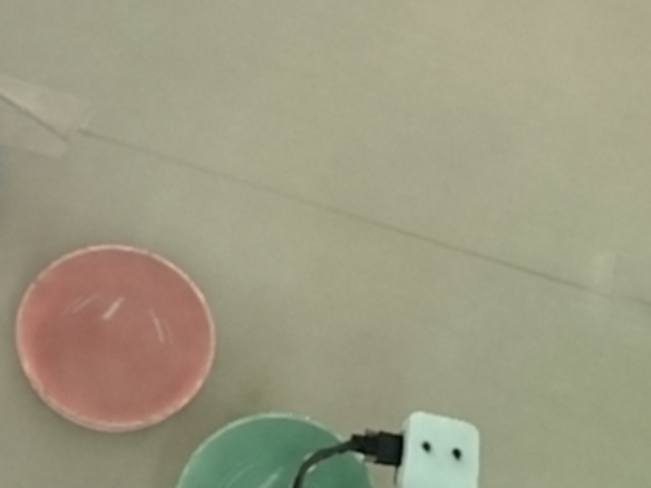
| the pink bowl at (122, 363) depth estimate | 4 feet |
